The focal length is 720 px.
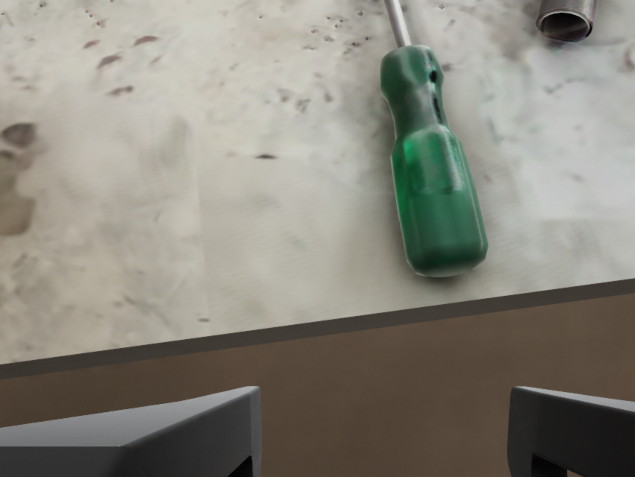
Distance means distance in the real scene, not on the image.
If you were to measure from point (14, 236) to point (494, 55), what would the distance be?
0.196m

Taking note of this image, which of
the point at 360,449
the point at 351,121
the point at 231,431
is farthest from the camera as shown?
the point at 360,449

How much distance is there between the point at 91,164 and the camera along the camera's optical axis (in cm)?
27.3

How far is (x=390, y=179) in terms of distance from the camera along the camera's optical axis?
0.268 meters

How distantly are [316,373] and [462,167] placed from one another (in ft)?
2.581

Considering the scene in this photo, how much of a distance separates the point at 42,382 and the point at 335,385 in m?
0.407

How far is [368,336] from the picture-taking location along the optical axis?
3.328 ft

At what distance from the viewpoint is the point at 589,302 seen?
3.355 ft

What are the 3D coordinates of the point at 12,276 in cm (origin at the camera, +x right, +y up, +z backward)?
(-11.0, -1.4, -26.0)

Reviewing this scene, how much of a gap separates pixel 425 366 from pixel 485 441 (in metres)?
0.127

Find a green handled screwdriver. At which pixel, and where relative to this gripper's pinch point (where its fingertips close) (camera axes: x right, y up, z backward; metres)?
[452,230], offset (0.032, 0.035, -0.105)

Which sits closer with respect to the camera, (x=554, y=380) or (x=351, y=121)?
(x=351, y=121)

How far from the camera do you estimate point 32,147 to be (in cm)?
27.5

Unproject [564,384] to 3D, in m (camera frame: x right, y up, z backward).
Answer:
(0.342, -0.201, -0.988)

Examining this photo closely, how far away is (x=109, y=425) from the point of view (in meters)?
0.068

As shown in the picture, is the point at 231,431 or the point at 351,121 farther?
the point at 351,121

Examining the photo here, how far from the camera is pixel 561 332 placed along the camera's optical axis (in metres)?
1.010

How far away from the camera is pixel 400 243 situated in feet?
0.855
